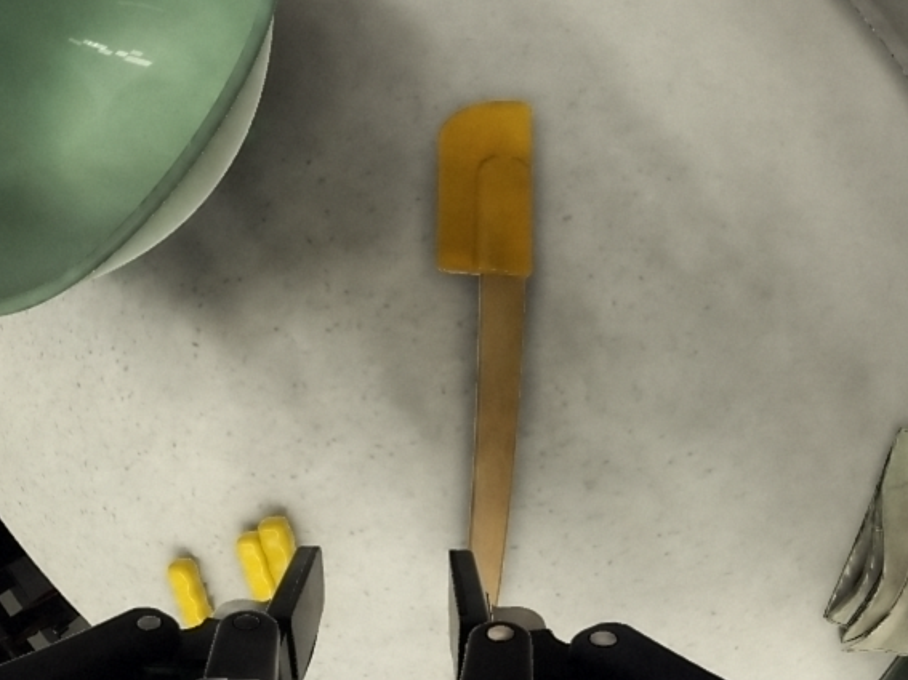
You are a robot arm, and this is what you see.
- Looking at the image, is the light green bowl @ column 72, row 16 situated on the gripper's left or right?
- Relative to the end effector, the light green bowl @ column 72, row 16 falls on the left.
- What is the two-direction offset between the gripper axis and the spatula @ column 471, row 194? No need to be exact.
- The sideways and vertical offset from the gripper's axis to the spatula is 0.03m to the right and 0.12m up.
- How much do the fingers need to go left or right to get in line with the surface at column 838, row 551? No need to be exact.
- Lining my fingers up with the surface at column 838, row 551 takes a sideways move of 0.25m to the right.
- Tell me how much farther the gripper must advance to line up with the light green bowl @ column 72, row 16. No need to be exact.
- In the pointing direction, the distance still to close between the jaws and the light green bowl @ column 72, row 16 is 0.02m.
- Fingertips to the surface at column 540, row 130, what's the distance? No need to be exact.
- The straight-line distance between the gripper tips and the surface at column 540, row 130 is 0.17m.
- what's the in-plane offset to the surface at column 90, row 156 from the tool tip's line
No need to be exact.
- Relative to where the gripper currently aims, the surface at column 90, row 156 lies 0.14m to the left and 0.14m up.
- Going 0.03m along the direction the fingers point: short of the spatula still?
- Yes
